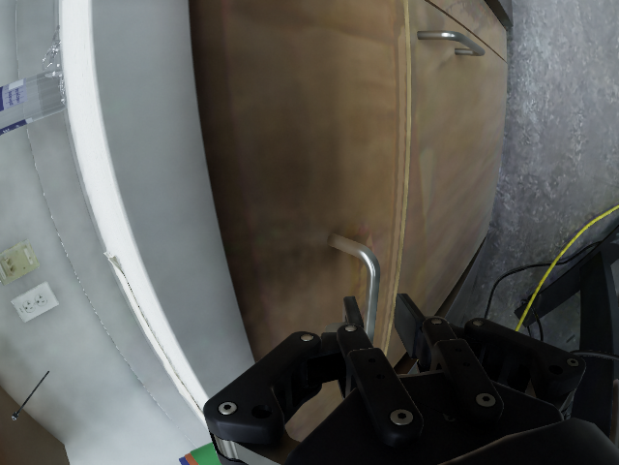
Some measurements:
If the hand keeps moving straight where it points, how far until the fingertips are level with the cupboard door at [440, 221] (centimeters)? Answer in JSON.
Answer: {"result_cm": 18.5}
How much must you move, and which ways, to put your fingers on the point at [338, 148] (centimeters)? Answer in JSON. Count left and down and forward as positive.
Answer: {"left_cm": 2.1, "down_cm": -9.1, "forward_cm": 1.6}
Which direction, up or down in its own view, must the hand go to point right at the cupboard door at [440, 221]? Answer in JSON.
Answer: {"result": "up"}
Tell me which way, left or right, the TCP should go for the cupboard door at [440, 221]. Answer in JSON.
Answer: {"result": "right"}
